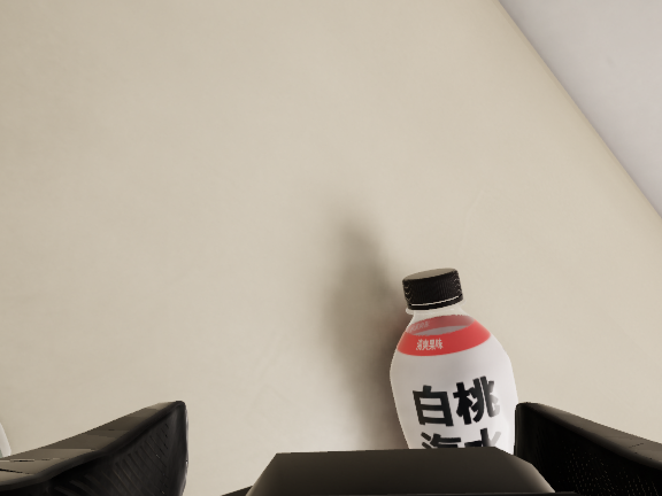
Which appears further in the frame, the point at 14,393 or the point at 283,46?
the point at 283,46

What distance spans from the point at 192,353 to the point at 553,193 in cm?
31.7

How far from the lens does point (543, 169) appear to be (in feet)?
1.222

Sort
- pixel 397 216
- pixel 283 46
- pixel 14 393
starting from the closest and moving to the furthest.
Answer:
pixel 14 393 < pixel 283 46 < pixel 397 216

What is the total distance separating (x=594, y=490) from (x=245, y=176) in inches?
7.71

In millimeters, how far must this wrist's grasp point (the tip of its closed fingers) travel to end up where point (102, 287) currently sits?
134

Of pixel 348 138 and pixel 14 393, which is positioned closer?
pixel 14 393

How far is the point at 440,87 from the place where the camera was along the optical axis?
0.316 m

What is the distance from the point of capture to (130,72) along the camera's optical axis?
20.9cm

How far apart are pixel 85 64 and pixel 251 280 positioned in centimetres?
12.3

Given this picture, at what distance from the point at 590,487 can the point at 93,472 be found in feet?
0.291

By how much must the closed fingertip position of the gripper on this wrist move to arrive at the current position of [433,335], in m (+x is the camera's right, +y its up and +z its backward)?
(0.049, 0.004, -0.117)

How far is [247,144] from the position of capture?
0.776 ft

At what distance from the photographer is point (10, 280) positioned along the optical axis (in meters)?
0.179

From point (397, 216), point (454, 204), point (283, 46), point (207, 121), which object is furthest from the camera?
point (454, 204)

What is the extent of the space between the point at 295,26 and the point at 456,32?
5.32 inches

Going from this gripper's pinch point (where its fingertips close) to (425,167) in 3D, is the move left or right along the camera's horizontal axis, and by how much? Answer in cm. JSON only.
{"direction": "right", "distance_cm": 5.9}

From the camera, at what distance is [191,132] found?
8.72 inches

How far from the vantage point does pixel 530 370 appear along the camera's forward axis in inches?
13.64

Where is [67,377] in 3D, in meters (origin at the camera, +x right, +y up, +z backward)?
(-0.109, -0.053, -0.187)

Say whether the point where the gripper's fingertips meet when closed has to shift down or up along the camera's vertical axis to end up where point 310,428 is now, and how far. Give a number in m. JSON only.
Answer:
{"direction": "down", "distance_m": 0.048}

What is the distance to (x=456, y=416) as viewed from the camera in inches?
8.77

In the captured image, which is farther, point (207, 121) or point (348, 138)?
point (348, 138)

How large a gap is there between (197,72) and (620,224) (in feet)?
1.334

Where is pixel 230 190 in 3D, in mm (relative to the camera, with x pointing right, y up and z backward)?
(-51, 30, -230)

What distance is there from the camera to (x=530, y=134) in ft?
1.201

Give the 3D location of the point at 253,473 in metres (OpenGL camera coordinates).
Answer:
(-0.039, -0.113, -0.226)
